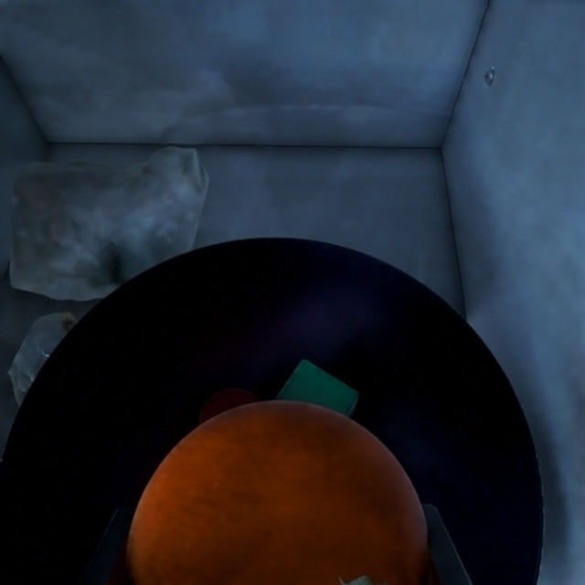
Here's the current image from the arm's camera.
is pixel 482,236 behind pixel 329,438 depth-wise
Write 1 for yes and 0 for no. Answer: 1
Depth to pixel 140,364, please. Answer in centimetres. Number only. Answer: 22.4
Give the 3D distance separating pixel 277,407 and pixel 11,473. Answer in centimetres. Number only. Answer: 10.0
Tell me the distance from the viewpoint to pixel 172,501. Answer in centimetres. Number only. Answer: 11.4
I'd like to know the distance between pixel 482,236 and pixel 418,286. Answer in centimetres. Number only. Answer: 6.5
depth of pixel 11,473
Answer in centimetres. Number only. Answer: 17.1
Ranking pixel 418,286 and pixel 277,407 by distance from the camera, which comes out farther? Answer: pixel 418,286
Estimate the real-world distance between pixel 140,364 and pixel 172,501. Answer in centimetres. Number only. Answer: 11.8
